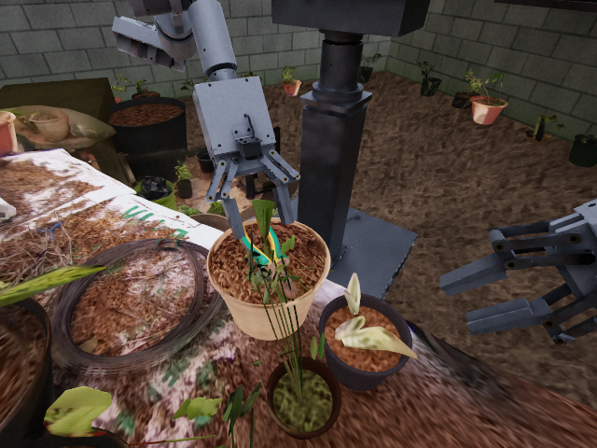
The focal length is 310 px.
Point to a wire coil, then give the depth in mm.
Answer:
[125,367], 461 mm

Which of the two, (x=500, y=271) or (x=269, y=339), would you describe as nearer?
(x=500, y=271)

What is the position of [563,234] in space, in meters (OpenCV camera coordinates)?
(0.211, 0.009, 0.264)

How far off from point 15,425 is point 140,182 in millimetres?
1711

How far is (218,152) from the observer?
0.403 meters

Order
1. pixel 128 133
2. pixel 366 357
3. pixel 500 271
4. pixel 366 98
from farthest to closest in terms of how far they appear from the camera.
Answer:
pixel 128 133, pixel 366 98, pixel 366 357, pixel 500 271

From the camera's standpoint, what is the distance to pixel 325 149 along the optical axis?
0.884m

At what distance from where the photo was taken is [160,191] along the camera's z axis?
1.796m

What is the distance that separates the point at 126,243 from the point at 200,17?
0.484 m

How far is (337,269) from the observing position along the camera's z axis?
3.882 feet

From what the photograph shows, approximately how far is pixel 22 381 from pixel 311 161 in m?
0.787

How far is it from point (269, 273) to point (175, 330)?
0.240 m

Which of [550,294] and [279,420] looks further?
[279,420]

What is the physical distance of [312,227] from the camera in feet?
3.549

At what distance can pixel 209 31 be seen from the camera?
39.7cm

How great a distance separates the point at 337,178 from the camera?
92.1 cm

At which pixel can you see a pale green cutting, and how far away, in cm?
(376, 343), 44.5 cm

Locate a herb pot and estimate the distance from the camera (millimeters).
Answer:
(311, 391), 422 millimeters

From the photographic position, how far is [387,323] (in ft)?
1.593

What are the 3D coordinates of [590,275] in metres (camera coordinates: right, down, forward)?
(0.238, 0.042, 0.272)

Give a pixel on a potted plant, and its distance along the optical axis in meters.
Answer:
(66, 409), 0.201 meters
